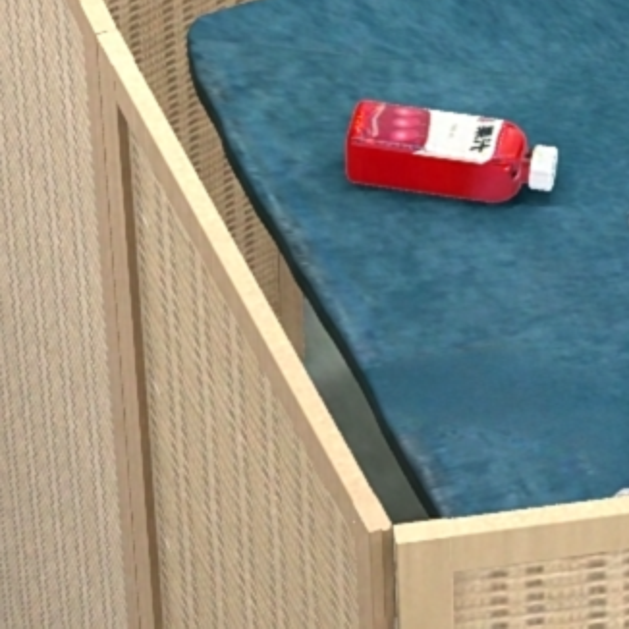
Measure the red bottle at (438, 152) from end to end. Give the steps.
Real size ≈ 16.8 cm
Opposite edges: (347, 139), (530, 165)
Apparent size = √((530 − 347)² + (165 − 139)²) = 185 px
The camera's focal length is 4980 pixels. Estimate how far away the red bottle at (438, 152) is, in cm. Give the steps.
Distance from the camera = focal length × real size ÷ apparent size = 4980 × 16.8 ÷ 185 = 452.2 cm
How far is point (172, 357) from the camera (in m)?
3.418
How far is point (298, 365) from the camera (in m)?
3.112
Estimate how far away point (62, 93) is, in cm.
352.0
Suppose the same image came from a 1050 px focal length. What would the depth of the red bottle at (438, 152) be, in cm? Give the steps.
Distance from the camera = focal length × real size ÷ apparent size = 1050 × 16.8 ÷ 185 = 95.4 cm
